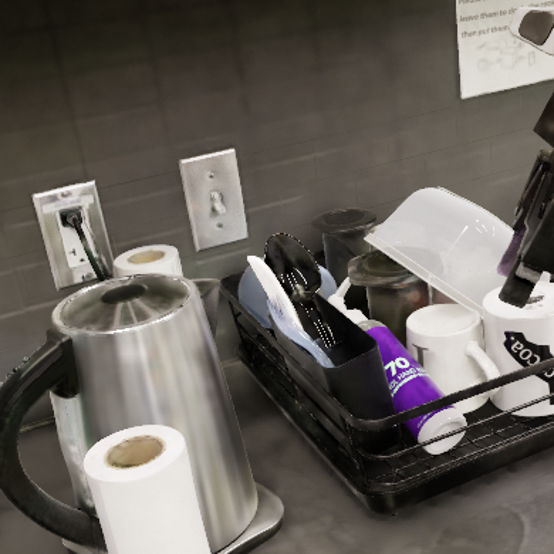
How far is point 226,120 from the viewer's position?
3.386 ft

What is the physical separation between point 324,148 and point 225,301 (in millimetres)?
225

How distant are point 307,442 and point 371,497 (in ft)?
0.55

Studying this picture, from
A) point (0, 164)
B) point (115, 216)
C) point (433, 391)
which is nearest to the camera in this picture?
point (433, 391)

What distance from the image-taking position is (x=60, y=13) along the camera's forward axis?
932 millimetres

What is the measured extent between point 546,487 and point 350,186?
1.548 feet

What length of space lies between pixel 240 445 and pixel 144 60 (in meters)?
0.44

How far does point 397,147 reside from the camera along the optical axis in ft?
3.70

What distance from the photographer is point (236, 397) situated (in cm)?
104.7

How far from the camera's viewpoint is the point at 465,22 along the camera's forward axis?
43.75 inches

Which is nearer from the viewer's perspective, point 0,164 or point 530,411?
point 530,411

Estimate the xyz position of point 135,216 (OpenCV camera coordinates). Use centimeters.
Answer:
(-15.9, -6.8, 102.5)

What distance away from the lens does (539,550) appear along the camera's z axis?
72.5cm

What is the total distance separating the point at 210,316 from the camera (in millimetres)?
780

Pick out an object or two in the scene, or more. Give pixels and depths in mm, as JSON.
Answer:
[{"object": "black dish rack", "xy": [361, 424], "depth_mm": 724}]

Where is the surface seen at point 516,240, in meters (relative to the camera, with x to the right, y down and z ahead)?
(0.196, -0.030, 0.714)

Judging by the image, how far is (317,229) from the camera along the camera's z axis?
1.03 meters
